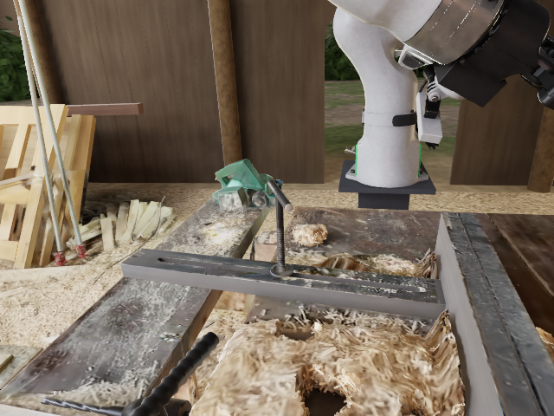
Q: What's the distance between the spot at (111, 347) and the spot at (440, 261)? Give it in cm. Digits only.
A: 50.5
Q: Tell me the distance from the viewpoint to the spot at (484, 365). Give it in cm. Digits only.
A: 27.1
Q: Camera-to-spot at (440, 261) range? Give it in cm. Digits only.
A: 48.8
